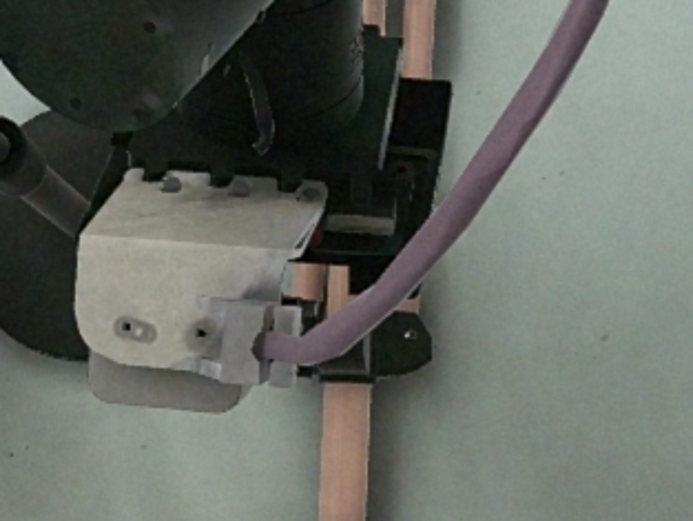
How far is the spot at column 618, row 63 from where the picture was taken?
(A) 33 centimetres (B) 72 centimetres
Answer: B
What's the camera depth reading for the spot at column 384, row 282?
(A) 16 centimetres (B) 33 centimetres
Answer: B
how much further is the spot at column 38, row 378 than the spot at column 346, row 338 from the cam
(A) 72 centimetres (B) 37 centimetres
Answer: B
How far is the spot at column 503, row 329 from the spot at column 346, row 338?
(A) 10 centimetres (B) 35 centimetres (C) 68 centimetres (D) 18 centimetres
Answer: B
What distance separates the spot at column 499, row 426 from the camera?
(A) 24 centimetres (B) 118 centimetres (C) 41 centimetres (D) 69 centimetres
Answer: D
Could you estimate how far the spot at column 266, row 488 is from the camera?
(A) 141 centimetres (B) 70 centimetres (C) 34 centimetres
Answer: B
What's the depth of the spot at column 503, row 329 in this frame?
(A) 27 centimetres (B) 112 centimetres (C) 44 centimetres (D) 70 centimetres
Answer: D
